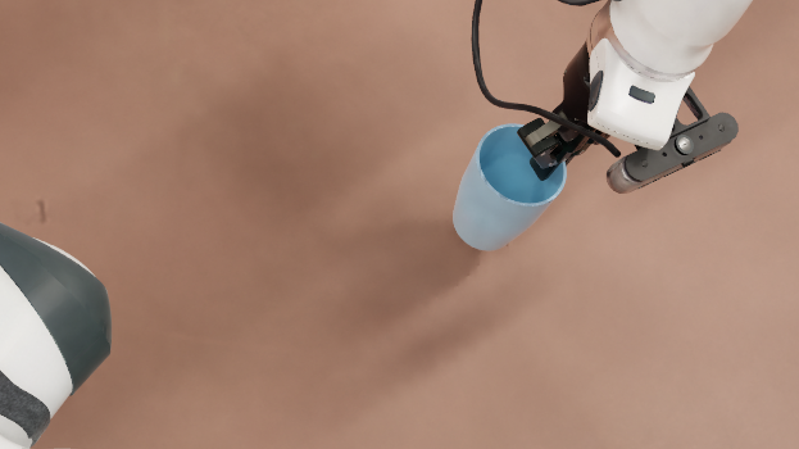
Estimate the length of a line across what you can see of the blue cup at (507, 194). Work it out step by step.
True span: about 7.6 cm
Opposite edges: (469, 161), (536, 220)
Apparent span = sqrt((536 - 469)^2 + (220 - 161)^2) = 89 px
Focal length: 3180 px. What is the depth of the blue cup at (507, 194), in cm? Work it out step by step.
Depth = focal length * true span / apparent span = 3180 * 7.6 / 89 = 271.6 cm
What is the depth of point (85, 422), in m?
2.544
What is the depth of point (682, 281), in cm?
279.5
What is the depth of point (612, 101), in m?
2.455
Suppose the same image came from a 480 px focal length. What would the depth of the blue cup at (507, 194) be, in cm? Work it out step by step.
Depth = focal length * true span / apparent span = 480 * 7.6 / 89 = 41.0 cm
